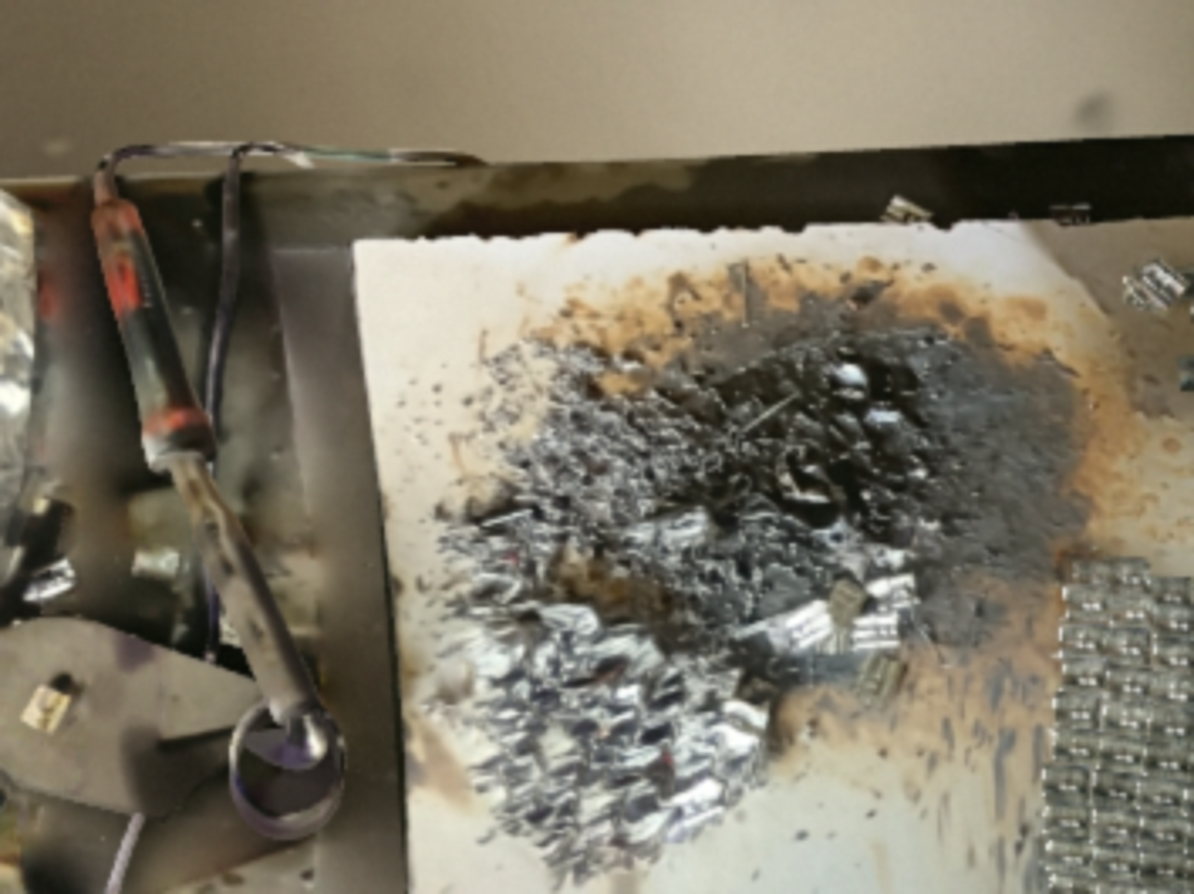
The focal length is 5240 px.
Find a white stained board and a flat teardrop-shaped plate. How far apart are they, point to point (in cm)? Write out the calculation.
White stained board: pixel (777, 443), depth ≈ 208.9 cm
Flat teardrop-shaped plate: pixel (139, 713), depth ≈ 208.2 cm
Offset in the image plane ≈ 27.6 cm
Depth offset = 208.9 - 208.2 = 0.7 cm
Distance = √(offset in the image plane² + depth offset²) = √(27.6² + 0.7²) = 27.6 cm
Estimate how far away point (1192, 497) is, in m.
2.078
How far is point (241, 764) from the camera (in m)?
2.073
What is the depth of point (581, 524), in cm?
208.0
